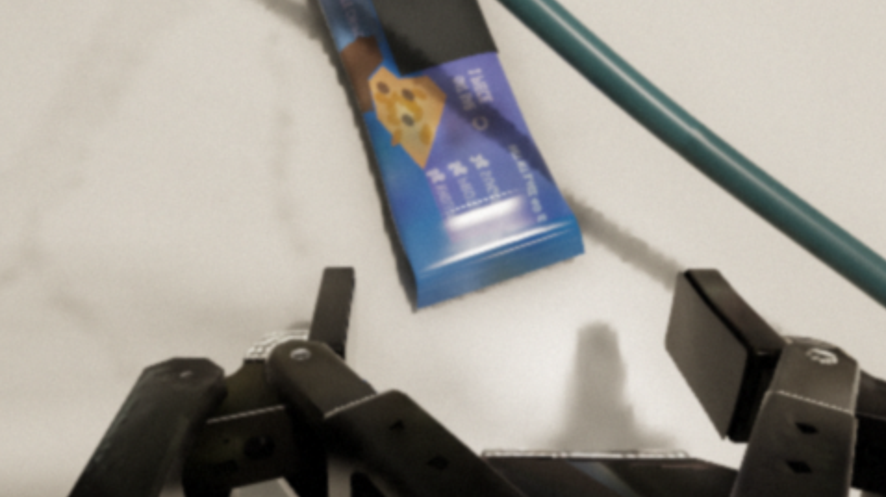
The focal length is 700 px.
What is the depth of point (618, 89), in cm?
15.7
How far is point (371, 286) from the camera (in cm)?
20.2
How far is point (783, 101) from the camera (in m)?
0.213
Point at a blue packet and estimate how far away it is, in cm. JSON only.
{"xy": [429, 15], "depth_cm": 20.6}
